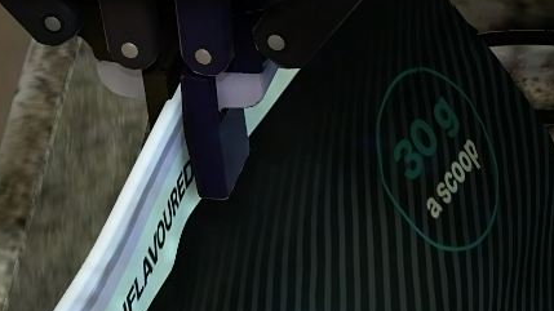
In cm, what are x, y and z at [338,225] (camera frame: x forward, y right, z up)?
(74.3, 1.6, -1.8)

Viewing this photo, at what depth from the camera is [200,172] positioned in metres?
0.675

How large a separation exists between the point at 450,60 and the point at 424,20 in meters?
0.014

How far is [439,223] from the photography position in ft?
2.527

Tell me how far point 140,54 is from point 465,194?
155 mm

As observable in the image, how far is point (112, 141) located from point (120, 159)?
0.64 inches

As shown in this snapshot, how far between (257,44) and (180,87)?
3.1 centimetres

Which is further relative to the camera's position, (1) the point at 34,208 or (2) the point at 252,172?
(1) the point at 34,208

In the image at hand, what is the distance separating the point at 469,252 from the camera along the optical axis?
77.6 centimetres

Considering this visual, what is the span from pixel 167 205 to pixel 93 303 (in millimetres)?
50

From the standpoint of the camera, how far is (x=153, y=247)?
659mm

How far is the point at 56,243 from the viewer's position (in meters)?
1.030

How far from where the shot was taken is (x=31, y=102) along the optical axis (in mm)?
1039

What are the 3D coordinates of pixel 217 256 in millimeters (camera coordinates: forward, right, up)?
(703, -15, -25)

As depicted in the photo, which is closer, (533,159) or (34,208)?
(533,159)

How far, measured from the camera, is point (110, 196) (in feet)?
3.679

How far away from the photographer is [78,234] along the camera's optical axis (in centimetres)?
106.5

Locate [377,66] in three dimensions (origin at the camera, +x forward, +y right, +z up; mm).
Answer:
(765, 27, 24)

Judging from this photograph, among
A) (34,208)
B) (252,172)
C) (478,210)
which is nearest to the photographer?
(252,172)

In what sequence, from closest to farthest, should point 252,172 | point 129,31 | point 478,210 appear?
point 129,31 < point 252,172 < point 478,210

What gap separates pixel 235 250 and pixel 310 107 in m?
0.047

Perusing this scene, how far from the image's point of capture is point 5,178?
100.7 centimetres
